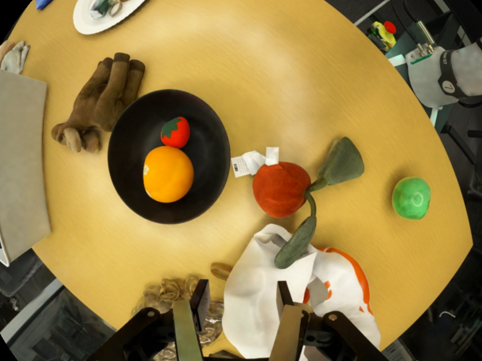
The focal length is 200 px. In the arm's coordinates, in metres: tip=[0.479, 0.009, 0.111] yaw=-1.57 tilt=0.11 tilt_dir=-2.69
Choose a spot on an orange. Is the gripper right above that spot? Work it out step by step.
Orange: pixel (162, 179)
Going straight down, the gripper lands at: (241, 216)
Offset right in the image ≈ -0.091 m
Offset up in the image ≈ 0.073 m
Image right, in the arm's axes = (cos(yaw), sin(yaw)) = (cos(-1.57), sin(-1.57)) = (0.001, -1.000)
Image up, in the arm's axes = (-sin(yaw), cos(yaw)) = (1.000, 0.001)
Move = offset right × image right + offset up × image up = -0.091 × (0.001, -1.000) + 0.073 × (1.000, 0.001) = (0.073, 0.091) m
Target = tip + move = (0.479, 0.009) + (0.073, 0.091) = (0.552, 0.100) m
Length of the move = √(0.073² + 0.091²) = 0.117 m
Lined up (within 0.02 m)? 0.117 ≥ 0.02, so no
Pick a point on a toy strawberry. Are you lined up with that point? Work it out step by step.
Toy strawberry: pixel (179, 136)
Going straight down, the gripper lands at: (241, 216)
Offset right in the image ≈ -0.077 m
Offset up in the image ≈ 0.123 m
Image right, in the arm's axes = (cos(yaw), sin(yaw)) = (cos(-1.57), sin(-1.57)) = (0.001, -1.000)
Image up, in the arm's axes = (-sin(yaw), cos(yaw)) = (1.000, 0.001)
Move = offset right × image right + offset up × image up = -0.077 × (0.001, -1.000) + 0.123 × (1.000, 0.001) = (0.123, 0.077) m
Target = tip + move = (0.479, 0.009) + (0.123, 0.077) = (0.602, 0.086) m
Length of the move = √(0.123² + 0.077²) = 0.145 m
Lined up (within 0.02 m)? 0.145 ≥ 0.02, so no
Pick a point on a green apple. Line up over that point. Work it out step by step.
Green apple: pixel (413, 207)
Going straight down, the gripper lands at: (241, 216)
Offset right in the image ≈ 0.279 m
Offset up in the image ≈ 0.024 m
Image right, in the arm's axes = (cos(yaw), sin(yaw)) = (cos(-1.57), sin(-1.57)) = (0.001, -1.000)
Image up, in the arm's axes = (-sin(yaw), cos(yaw)) = (1.000, 0.001)
Move = offset right × image right + offset up × image up = 0.279 × (0.001, -1.000) + 0.024 × (1.000, 0.001) = (0.024, -0.279) m
Target = tip + move = (0.479, 0.009) + (0.024, -0.279) = (0.503, -0.270) m
Length of the move = √(0.024² + (-0.279)²) = 0.280 m
Already lined up (within 0.02 m)? 0.280 ≥ 0.02, so no
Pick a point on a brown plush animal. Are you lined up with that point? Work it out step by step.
Brown plush animal: pixel (97, 113)
Going straight down, the gripper lands at: (241, 216)
Offset right in the image ≈ -0.211 m
Offset up in the image ≈ 0.171 m
Image right, in the arm's axes = (cos(yaw), sin(yaw)) = (cos(-1.57), sin(-1.57)) = (0.001, -1.000)
Image up, in the arm's axes = (-sin(yaw), cos(yaw)) = (1.000, 0.001)
Move = offset right × image right + offset up × image up = -0.211 × (0.001, -1.000) + 0.171 × (1.000, 0.001) = (0.171, 0.211) m
Target = tip + move = (0.479, 0.009) + (0.171, 0.211) = (0.650, 0.220) m
Length of the move = √(0.171² + 0.211²) = 0.272 m
Lined up (within 0.02 m)? 0.272 ≥ 0.02, so no
